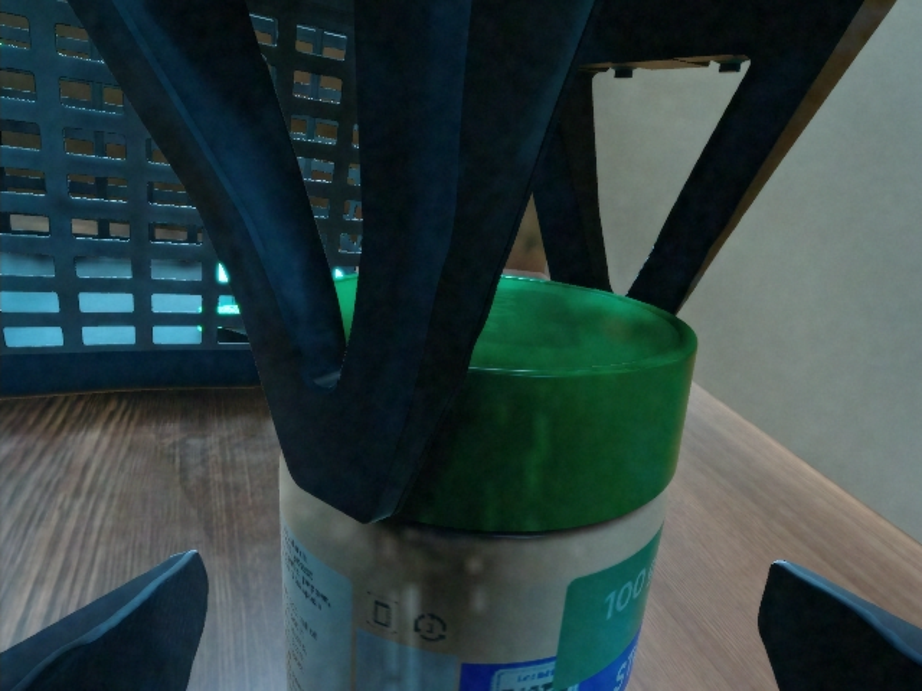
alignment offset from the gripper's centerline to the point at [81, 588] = Left by 6.7 inches / down by 4.3 inches
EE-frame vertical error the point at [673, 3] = Up by 3.8 inches
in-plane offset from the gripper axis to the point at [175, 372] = Left by 7.6 inches / down by 2.9 inches
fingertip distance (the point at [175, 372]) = 13.2 inches
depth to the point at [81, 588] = 9.7 inches
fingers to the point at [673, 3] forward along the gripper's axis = 1.3 inches
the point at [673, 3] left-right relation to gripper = Right
